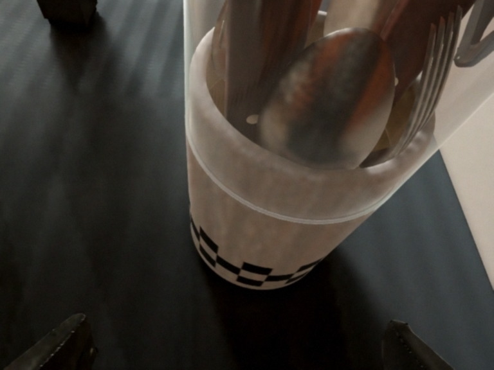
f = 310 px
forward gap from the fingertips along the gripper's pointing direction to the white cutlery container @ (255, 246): 6 centimeters.
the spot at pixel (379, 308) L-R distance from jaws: 10 centimeters right.
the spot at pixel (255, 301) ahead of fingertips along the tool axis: 10 centimeters.
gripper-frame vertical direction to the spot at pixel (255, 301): Down.
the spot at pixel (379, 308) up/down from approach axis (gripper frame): 11 centimeters down.
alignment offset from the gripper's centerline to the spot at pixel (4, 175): 19 centimeters left, 3 centimeters down.
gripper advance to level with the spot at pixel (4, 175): 16 centimeters.
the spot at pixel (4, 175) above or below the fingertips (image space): Above.
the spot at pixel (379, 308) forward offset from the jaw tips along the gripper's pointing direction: 10 centimeters.
